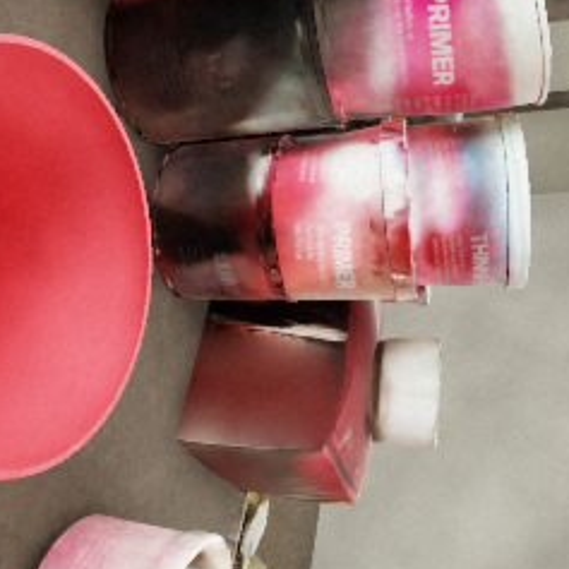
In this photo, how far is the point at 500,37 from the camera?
0.25 meters

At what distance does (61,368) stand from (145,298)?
3.6 cm

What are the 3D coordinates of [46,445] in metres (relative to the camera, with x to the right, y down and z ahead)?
(-0.062, 0.046, 0.149)

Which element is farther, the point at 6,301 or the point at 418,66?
the point at 418,66

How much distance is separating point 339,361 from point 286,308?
0.190 ft

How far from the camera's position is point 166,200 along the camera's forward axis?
1.137 feet

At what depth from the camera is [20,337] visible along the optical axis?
0.620 ft

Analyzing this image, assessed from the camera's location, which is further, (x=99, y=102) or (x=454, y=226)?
(x=454, y=226)

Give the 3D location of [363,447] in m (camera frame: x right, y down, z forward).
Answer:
(0.061, 0.122, 0.430)

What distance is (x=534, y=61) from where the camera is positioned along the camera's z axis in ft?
0.85

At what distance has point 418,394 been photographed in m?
0.39

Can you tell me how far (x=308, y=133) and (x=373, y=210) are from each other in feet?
0.39

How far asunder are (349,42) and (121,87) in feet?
0.43

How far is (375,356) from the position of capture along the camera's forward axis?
41.3 centimetres

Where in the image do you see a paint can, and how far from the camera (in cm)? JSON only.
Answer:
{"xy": [255, 15], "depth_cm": 27.9}

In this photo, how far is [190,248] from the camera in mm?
347

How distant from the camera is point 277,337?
40.8 cm

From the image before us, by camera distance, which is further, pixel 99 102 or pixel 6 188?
pixel 6 188
